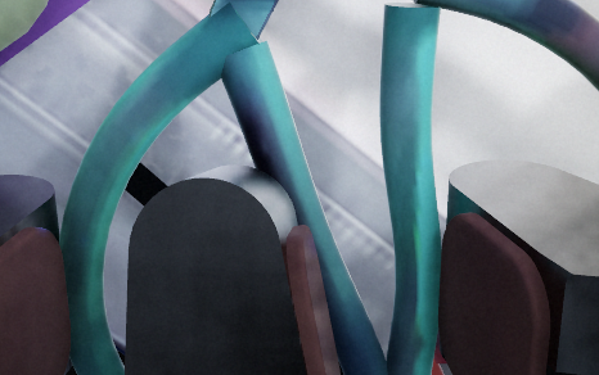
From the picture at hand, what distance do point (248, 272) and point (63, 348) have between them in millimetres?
49

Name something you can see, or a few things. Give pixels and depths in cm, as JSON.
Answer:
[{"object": "green handled scissors", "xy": [234, 18], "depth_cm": 15.3}]

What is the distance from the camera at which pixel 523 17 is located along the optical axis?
0.514ft

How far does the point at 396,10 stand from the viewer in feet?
0.511

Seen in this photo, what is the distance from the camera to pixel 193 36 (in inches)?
6.07

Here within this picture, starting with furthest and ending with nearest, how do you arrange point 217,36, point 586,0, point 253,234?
point 586,0 > point 217,36 > point 253,234

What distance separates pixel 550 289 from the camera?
133mm

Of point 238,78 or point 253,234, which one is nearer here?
point 253,234

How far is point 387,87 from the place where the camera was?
159 mm

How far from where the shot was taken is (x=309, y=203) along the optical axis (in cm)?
16.1

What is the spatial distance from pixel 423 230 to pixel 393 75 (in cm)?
2.7

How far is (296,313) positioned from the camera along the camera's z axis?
0.422 feet

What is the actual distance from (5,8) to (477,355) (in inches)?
3.86

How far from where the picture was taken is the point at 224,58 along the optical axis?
0.507ft

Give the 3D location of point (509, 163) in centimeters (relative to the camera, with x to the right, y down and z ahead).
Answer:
(3.7, -0.4, 17.0)

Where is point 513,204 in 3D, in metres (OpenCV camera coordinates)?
(0.033, 0.003, 0.152)

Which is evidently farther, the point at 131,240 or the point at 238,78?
the point at 238,78
